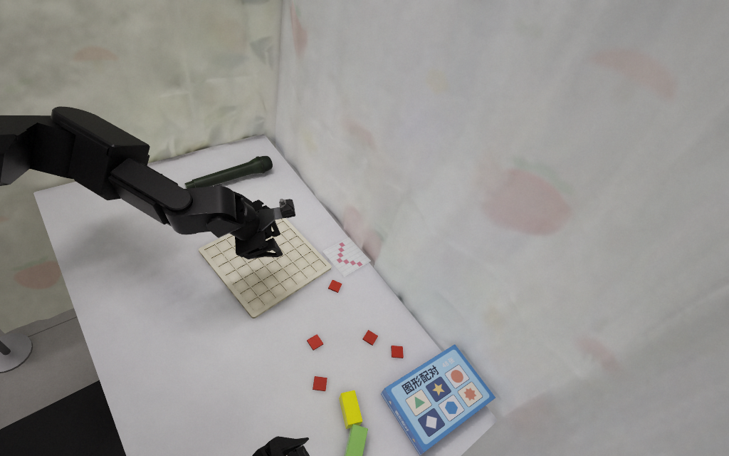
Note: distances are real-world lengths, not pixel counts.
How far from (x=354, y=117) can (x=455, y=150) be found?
24.6 centimetres

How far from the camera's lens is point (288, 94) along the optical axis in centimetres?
108.1

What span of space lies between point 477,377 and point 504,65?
1.982ft

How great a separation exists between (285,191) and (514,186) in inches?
26.07

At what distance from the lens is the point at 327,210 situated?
3.727 feet

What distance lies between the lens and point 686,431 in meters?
0.496

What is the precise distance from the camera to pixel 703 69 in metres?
0.425

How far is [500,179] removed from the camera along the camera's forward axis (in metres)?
0.654

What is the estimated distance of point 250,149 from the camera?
3.941 feet

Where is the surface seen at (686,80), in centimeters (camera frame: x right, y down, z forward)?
(35.5, -16.2, 44.2)

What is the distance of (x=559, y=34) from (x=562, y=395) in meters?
0.561

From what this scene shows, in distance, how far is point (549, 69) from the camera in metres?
0.527

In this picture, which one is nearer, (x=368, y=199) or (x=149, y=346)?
(x=149, y=346)

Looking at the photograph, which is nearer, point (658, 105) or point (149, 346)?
point (658, 105)

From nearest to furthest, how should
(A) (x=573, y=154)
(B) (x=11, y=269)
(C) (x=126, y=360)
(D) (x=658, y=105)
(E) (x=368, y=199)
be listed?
(D) (x=658, y=105), (A) (x=573, y=154), (C) (x=126, y=360), (E) (x=368, y=199), (B) (x=11, y=269)

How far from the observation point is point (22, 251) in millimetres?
1042

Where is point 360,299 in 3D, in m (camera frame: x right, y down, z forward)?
(-0.009, 0.168, 0.943)
